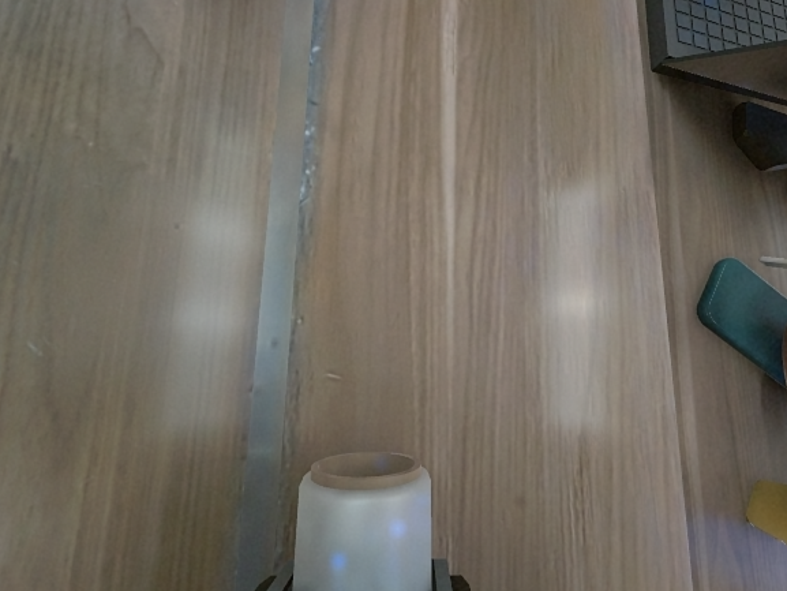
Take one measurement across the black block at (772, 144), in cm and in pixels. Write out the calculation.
Physical size ≈ 6.7 cm
Endpoints: (767, 108), (777, 170)
Size in pixels = √((777 − 767)² + (170 − 108)²) = 63 px
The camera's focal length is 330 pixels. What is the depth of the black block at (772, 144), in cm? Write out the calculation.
Depth = focal length × physical size ÷ size in pixels = 330 × 6.7 ÷ 63 = 35.1 cm
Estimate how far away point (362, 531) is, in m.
0.097
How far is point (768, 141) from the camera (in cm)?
33.8
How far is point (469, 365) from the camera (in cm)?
20.2
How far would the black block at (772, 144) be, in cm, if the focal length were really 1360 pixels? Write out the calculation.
Depth = focal length × physical size ÷ size in pixels = 1360 × 6.7 ÷ 63 = 144.6 cm
